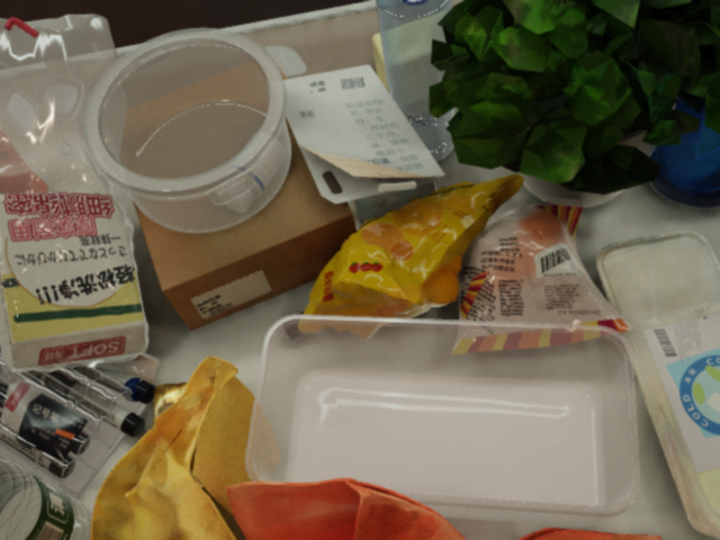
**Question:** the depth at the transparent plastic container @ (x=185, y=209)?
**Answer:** 68.7 centimeters

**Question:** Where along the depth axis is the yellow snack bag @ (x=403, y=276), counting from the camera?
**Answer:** 67.9 centimeters

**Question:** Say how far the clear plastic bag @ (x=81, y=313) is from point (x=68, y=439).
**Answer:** 10.7 centimeters

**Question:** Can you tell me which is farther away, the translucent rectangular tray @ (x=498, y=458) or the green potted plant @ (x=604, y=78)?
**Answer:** the translucent rectangular tray

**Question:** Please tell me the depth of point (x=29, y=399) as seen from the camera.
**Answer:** 72.9 centimeters

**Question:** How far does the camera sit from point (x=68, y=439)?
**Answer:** 70.9 centimeters

